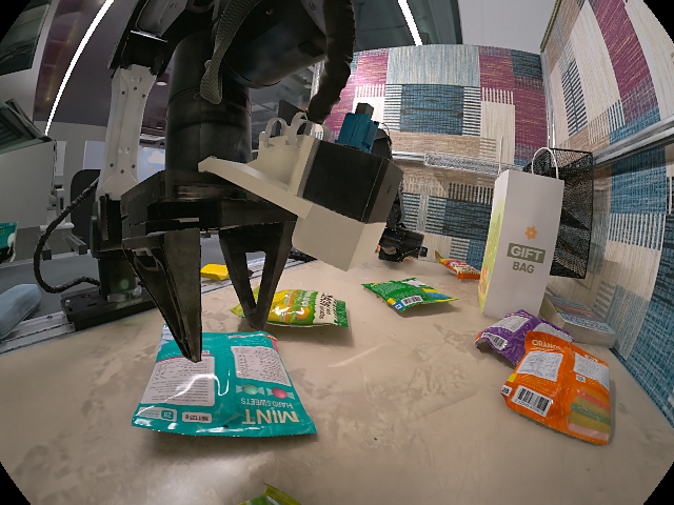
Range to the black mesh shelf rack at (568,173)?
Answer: 48.0 cm
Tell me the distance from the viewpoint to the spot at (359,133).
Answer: 10.3 cm
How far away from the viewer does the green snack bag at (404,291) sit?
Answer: 48.8 cm
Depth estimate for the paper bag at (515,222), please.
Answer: 40.2 cm
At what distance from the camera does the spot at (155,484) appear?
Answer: 9.9 cm
